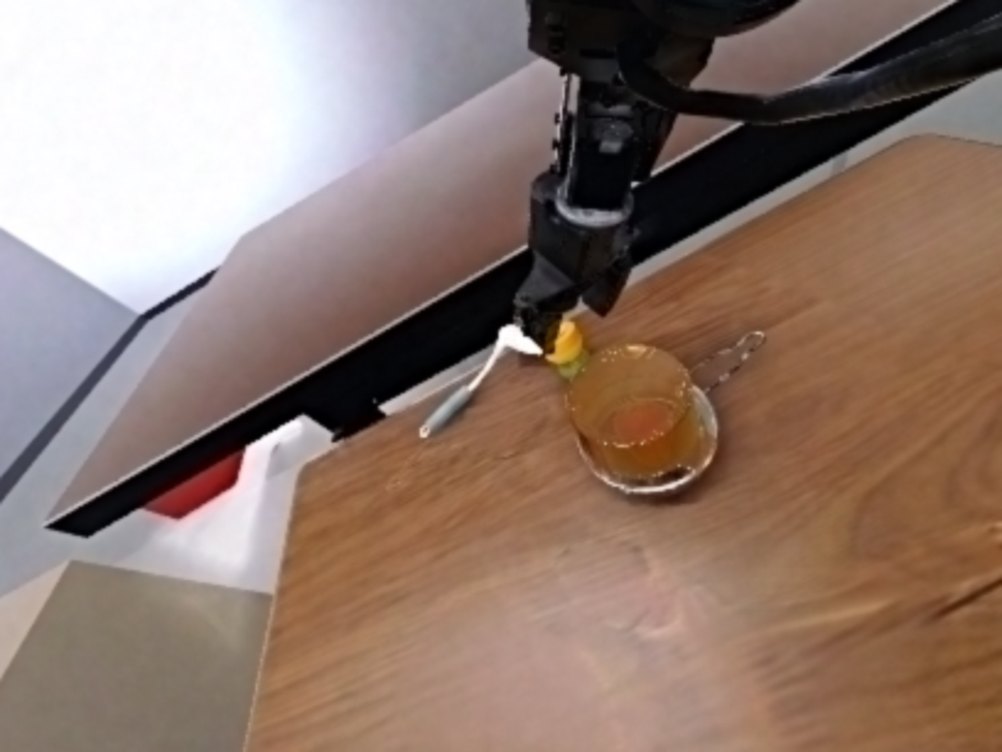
In the real world, how wide is the amber bowl?
0.08m
Tell me the distance between the camera and the amber bowl.
0.21m
I need the actual distance from the amber bowl at column 642, row 423 to the white ladle at column 512, row 335, not the on-screen one.
0.18m
